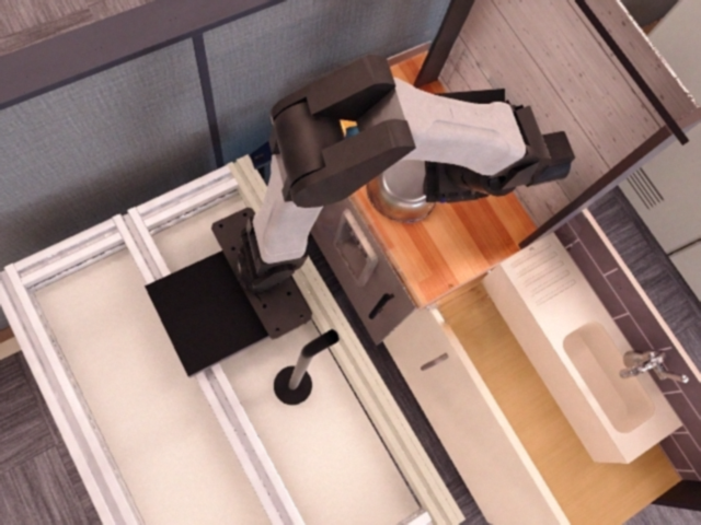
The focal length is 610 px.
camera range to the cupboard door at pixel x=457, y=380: 108.0 centimetres.
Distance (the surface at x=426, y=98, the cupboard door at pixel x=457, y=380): 64.5 centimetres.
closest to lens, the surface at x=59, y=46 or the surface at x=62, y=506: The surface at x=59, y=46.
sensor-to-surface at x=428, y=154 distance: 59.1 centimetres.
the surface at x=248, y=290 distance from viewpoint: 89.5 centimetres.
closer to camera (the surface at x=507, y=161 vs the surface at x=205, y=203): The surface at x=507, y=161.
